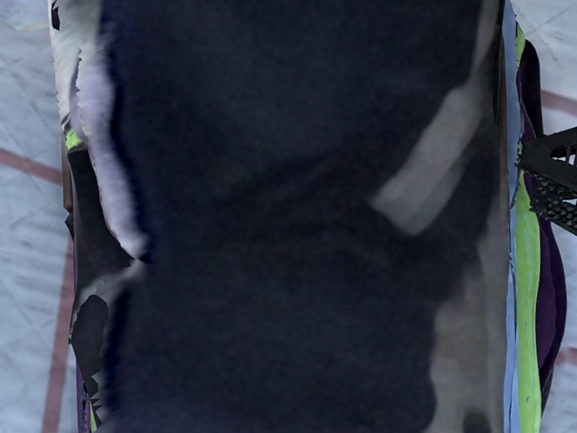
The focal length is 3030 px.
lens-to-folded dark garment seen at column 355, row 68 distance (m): 1.63
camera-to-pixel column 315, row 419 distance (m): 1.54
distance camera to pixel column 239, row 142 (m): 1.59
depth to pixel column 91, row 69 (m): 1.58
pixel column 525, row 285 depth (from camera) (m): 1.68
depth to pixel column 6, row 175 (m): 1.68
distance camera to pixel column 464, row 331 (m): 1.59
